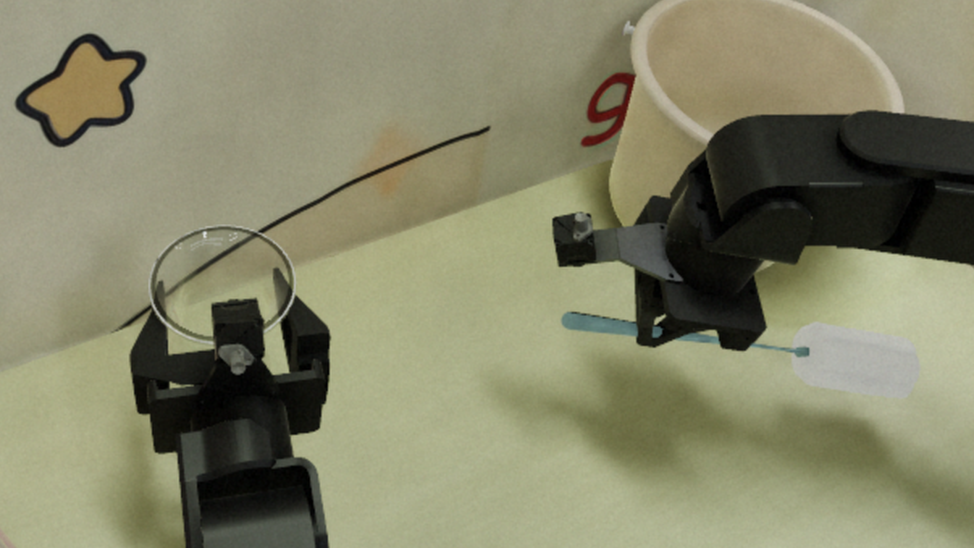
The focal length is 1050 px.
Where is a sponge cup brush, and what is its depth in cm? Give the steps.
Position in the image: (895, 358)
Edges: (829, 387), (840, 326)
Apparent size = √((840 − 829)² + (387 − 326)²) = 62 px
Real size ≈ 4.4 cm
Distance = focal length × real size / apparent size = 1050 × 4.4 / 62 = 74.5 cm
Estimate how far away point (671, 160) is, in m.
0.839
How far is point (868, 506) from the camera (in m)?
0.792
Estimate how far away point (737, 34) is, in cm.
93.6
